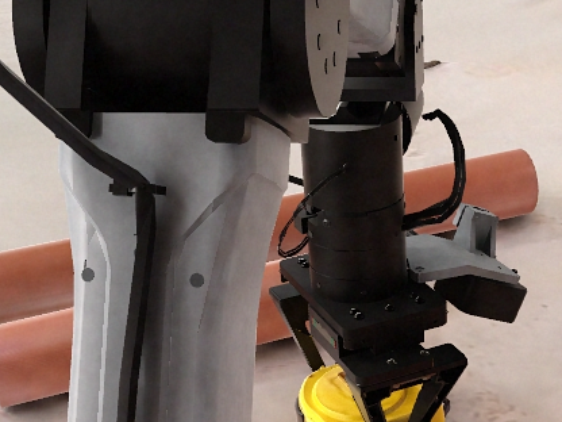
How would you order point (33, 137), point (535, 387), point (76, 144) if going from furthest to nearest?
point (33, 137) > point (535, 387) > point (76, 144)

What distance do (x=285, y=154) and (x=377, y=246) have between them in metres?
0.269

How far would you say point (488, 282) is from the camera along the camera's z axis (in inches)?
25.17

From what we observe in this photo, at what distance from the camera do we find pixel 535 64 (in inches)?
49.50

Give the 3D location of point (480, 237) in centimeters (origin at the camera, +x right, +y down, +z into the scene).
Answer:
(12.4, 1.7, 67.7)

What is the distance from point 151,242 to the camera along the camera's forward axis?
304 millimetres

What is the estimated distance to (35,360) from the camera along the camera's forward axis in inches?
28.77

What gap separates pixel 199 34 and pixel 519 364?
504mm

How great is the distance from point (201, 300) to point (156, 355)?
0.020 meters

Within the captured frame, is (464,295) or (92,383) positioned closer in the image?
(92,383)

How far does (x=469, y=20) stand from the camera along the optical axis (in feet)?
4.656

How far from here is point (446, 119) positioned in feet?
2.173

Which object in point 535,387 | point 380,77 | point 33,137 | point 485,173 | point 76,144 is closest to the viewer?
point 76,144

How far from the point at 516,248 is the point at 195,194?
24.59 inches

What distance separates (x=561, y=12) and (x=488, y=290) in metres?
0.863

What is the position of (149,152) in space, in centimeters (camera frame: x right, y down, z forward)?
(-3.8, -1.7, 31.1)

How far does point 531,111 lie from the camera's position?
1.137 metres

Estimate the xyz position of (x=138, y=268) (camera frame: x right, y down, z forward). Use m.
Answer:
(-0.040, 0.016, 0.303)

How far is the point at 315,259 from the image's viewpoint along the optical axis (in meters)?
0.620

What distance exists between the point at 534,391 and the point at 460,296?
0.120 meters

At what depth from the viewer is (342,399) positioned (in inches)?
26.19

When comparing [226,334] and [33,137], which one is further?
[33,137]
